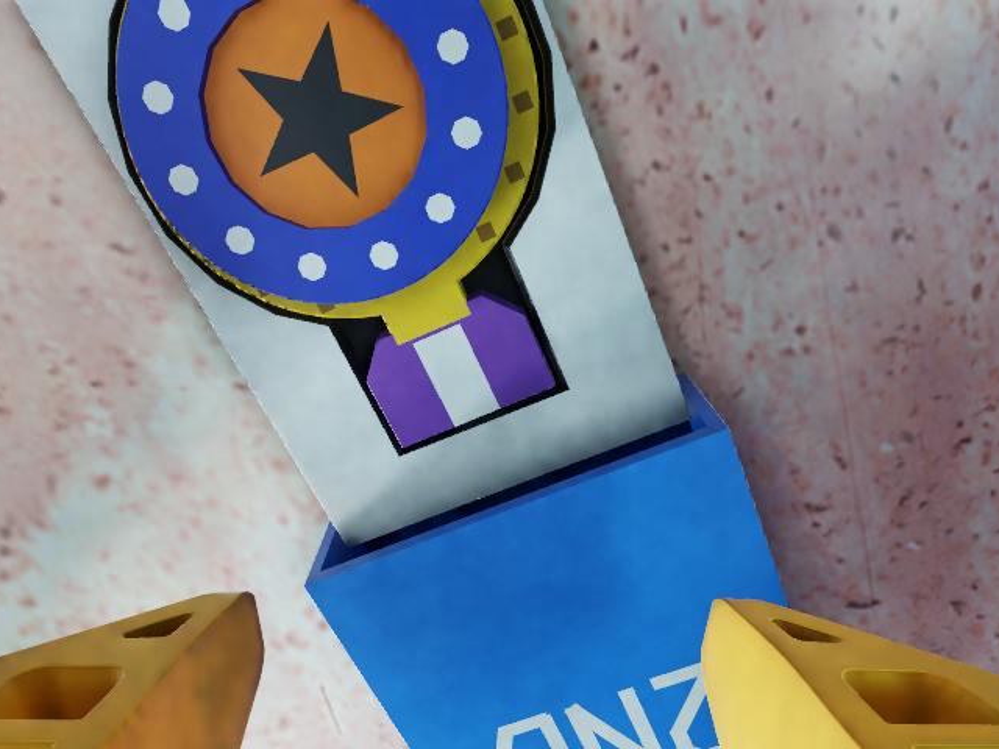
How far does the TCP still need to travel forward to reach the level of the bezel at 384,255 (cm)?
Around 3.9 centimeters to go.

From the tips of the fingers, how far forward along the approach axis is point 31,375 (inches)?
Approx. 2.4 inches.

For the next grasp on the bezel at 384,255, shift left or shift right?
Left.

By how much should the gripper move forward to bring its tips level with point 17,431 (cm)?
6.0 centimeters or so.

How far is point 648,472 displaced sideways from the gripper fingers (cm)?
Close to 3.1 centimeters right.

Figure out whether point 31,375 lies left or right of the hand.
Left for point 31,375.

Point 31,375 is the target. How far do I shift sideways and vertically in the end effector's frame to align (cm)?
Go 9.8 centimeters left and 1.1 centimeters up.

